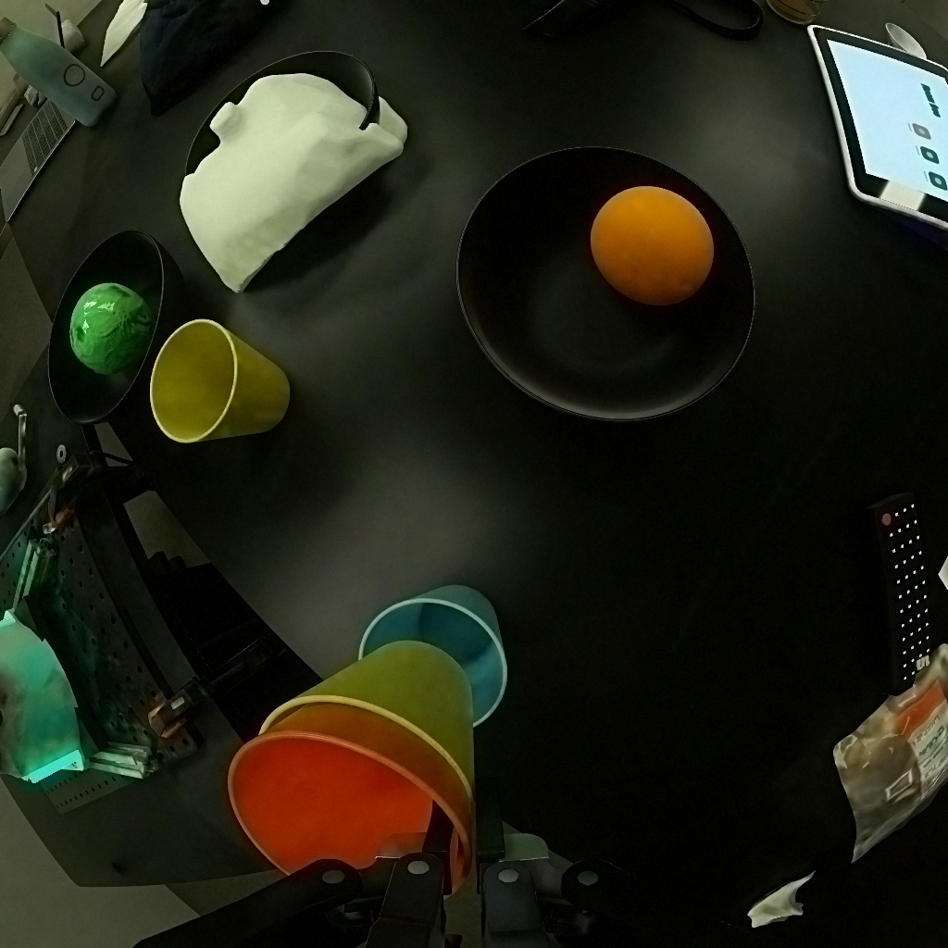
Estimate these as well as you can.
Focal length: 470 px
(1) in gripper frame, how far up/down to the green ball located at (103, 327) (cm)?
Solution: The up/down offset of the green ball located at (103, 327) from the tool axis, in the tool frame, is 22.0 cm up.
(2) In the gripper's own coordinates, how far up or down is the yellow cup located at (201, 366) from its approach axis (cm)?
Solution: The gripper's vertical error to the yellow cup located at (201, 366), expressed in its own frame, is 18.1 cm up.
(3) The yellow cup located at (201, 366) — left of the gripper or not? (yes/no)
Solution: Yes
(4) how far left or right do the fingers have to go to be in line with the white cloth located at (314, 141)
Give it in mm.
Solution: About 96 mm left.
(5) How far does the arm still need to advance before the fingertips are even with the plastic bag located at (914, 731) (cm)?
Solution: 9.4 cm in the pointing direction.
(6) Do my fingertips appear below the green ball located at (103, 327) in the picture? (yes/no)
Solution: Yes.
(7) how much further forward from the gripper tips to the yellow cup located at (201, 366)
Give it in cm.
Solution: Around 16.2 cm to go.
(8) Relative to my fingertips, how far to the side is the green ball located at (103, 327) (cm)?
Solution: Roughly 28.8 cm left for the green ball located at (103, 327).
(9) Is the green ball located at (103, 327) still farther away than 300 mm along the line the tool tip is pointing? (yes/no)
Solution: No
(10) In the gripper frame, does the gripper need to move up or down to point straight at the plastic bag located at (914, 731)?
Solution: For pointing at the plastic bag located at (914, 731), the required vertical shift in the gripper's frame is down.
